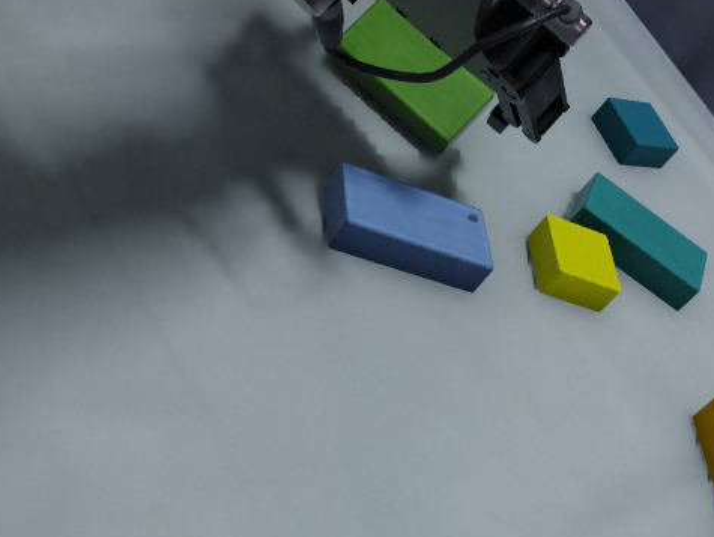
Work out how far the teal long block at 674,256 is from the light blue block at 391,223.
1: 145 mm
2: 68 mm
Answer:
1
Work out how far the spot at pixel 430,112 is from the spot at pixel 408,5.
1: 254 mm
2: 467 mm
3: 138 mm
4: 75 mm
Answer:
4
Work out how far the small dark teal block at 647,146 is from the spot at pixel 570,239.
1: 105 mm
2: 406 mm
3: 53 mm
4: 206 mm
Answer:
1
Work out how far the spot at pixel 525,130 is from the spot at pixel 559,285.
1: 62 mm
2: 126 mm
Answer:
1
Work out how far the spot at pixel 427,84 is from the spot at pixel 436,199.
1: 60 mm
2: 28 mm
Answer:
1
